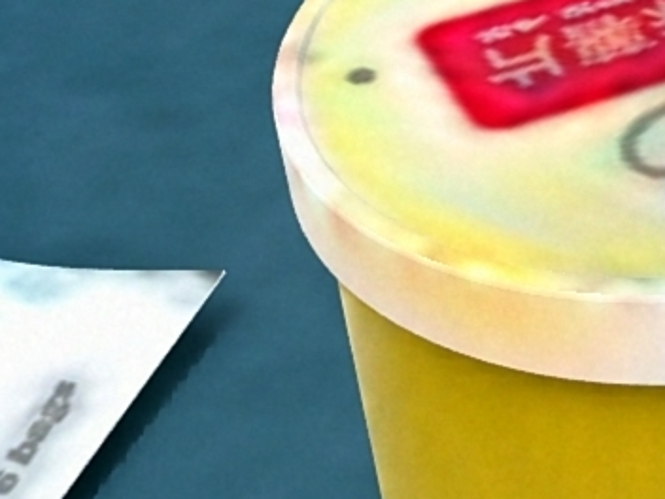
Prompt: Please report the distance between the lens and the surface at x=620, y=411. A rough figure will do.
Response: 18cm

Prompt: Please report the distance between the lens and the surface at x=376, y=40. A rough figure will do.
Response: 20cm

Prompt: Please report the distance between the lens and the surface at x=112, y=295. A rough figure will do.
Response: 32cm

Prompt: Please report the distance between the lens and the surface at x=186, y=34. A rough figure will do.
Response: 39cm

